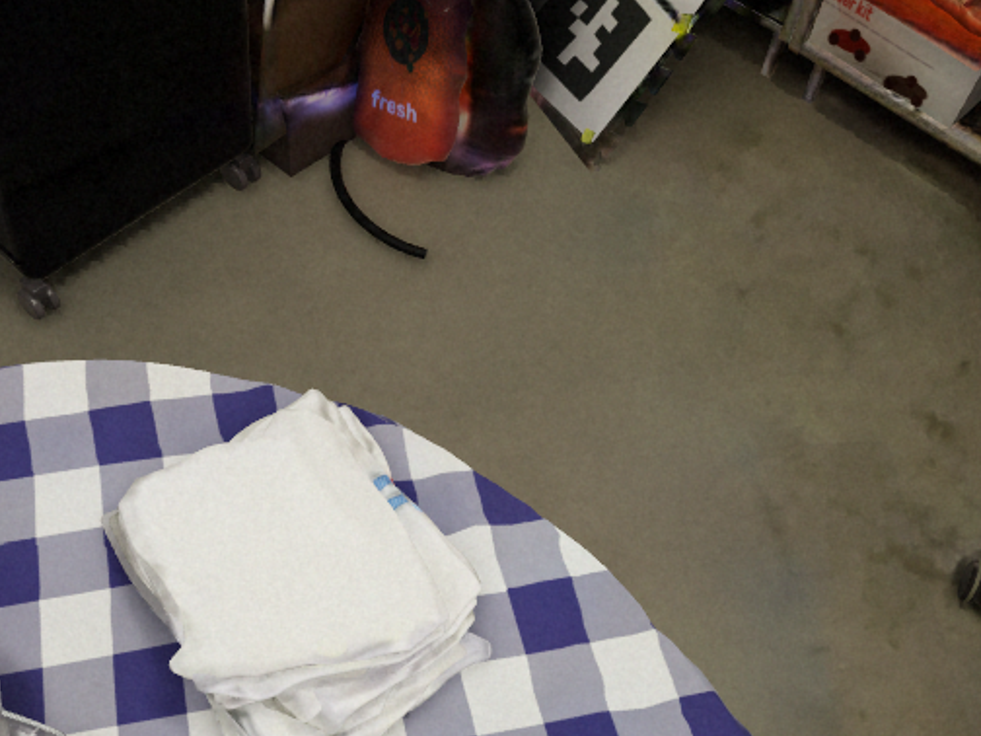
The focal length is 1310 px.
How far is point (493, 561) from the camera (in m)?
0.825
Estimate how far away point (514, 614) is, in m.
0.805
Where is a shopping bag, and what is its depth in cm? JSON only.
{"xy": [427, 88], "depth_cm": 182.0}
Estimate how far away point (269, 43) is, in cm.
182.1
